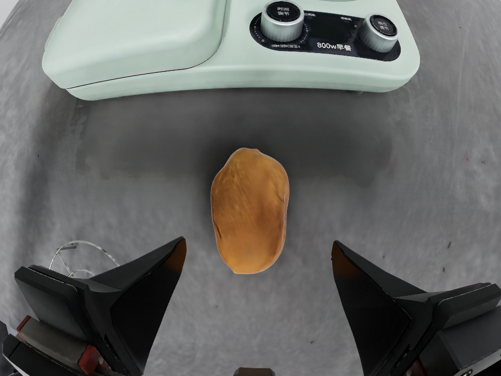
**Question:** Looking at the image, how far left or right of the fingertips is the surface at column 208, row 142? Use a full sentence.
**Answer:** I need to move sideways to line up with the surface at column 208, row 142, and the move is 4.8 centimetres to the left.

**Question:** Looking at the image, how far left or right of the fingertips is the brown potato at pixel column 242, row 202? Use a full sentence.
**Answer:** The side offset from the fingertips to the brown potato at pixel column 242, row 202 works out to 1.2 centimetres to the left.

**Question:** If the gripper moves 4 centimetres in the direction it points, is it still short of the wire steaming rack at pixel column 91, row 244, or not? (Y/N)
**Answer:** N

